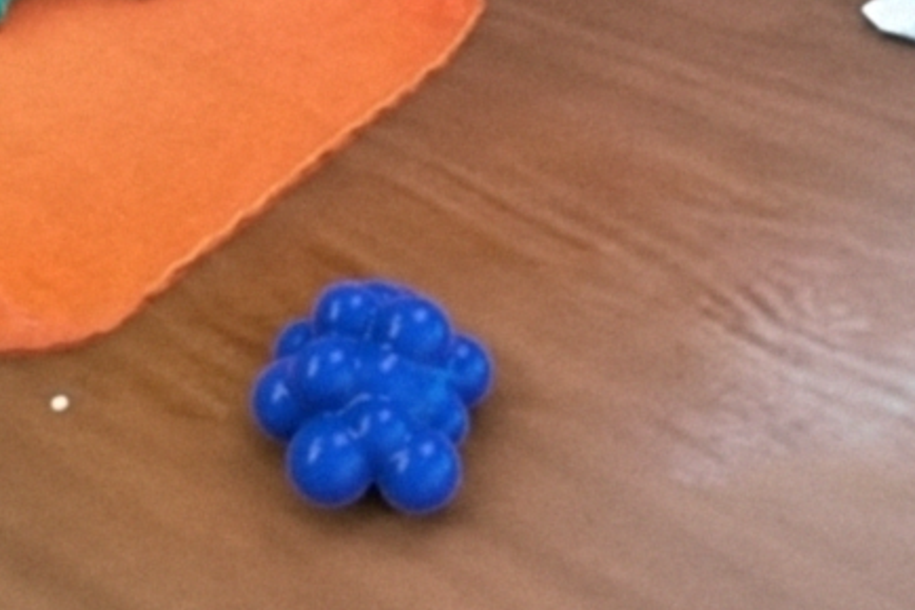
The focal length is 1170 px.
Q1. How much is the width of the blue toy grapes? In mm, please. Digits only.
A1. 42

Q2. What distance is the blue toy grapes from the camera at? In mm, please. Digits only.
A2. 232

